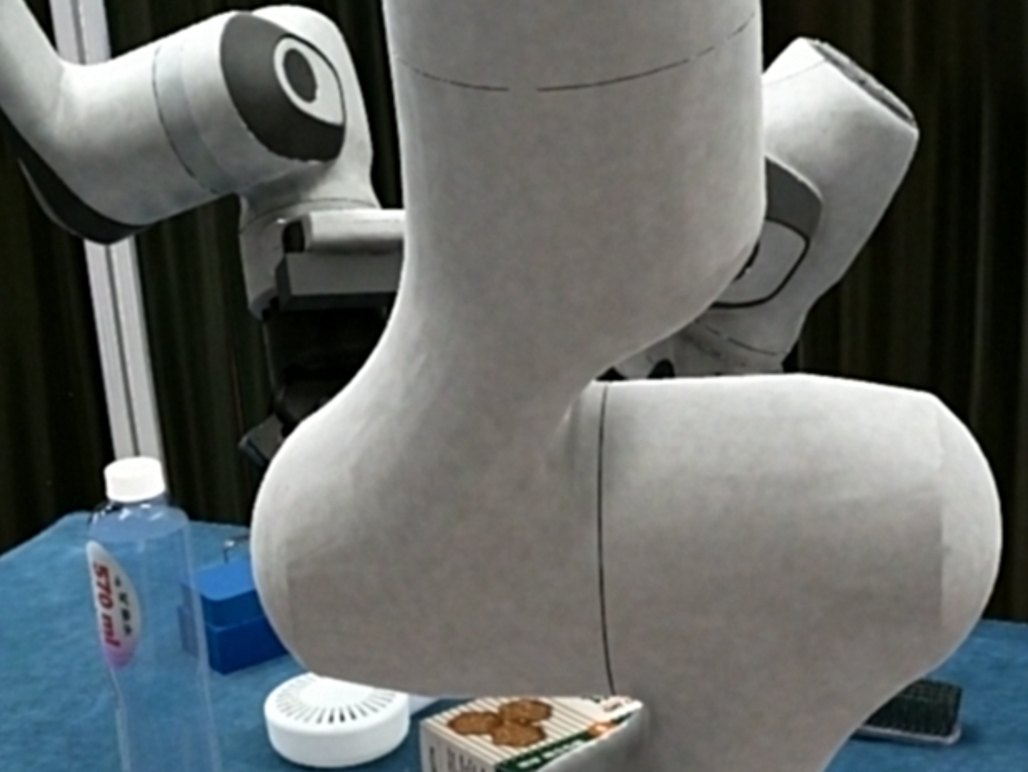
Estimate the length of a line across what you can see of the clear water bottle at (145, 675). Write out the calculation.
Actual size ~ 5.8 cm
Endpoints: (108, 681), (208, 666)
Size in pixels = sqrt((208 - 108)**2 + (681 - 666)**2) = 101 px
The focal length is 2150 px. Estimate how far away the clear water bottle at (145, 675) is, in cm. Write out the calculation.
Distance = focal length * actual size / size in pixels = 2150 * 5.8 / 101 = 123.5 cm
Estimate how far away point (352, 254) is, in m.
1.228
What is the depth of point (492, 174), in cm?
62.0
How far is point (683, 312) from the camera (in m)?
0.646
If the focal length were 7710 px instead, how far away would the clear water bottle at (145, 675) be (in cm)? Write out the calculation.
Distance = focal length * actual size / size in pixels = 7710 * 5.8 / 101 = 442.8 cm
